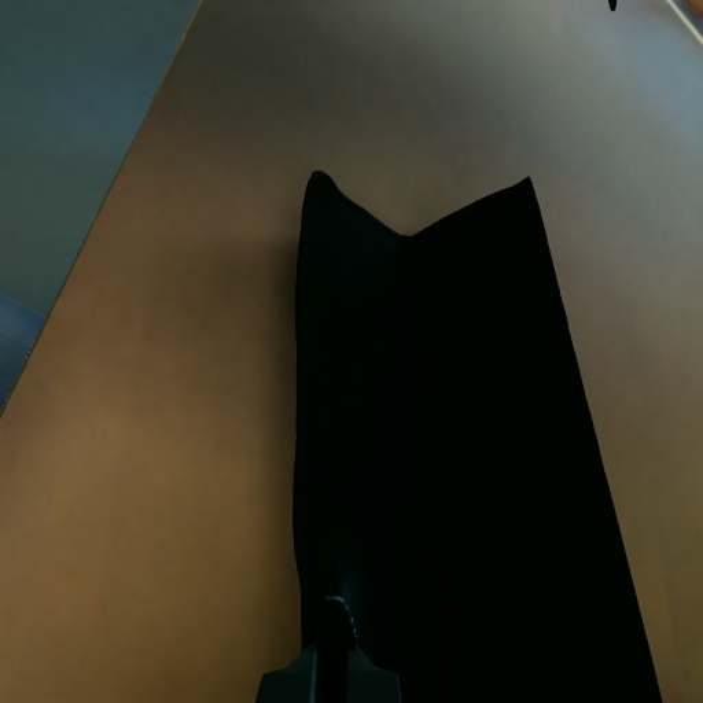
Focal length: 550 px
The spot at [547, 452] has a depth from the camera of 23.3 centimetres.
The depth of the spot at [479, 313] is 28.1 centimetres.
The segment joining the spot at [460, 702] and the spot at [386, 511] has a length of 7.7 centimetres.
From the viewpoint of this photo, the spot at [386, 511] is 23.6 centimetres away.
In camera coordinates, the spot at [460, 702] has a depth of 21.7 centimetres.
Looking through the camera, the spot at [339, 633] is about 16.4 centimetres away.
Comparing the spot at [114, 51] with the spot at [378, 505], the nearer to the camera is the spot at [378, 505].
The vector from the spot at [378, 505] to the spot at [479, 313] has a length of 11.1 centimetres.
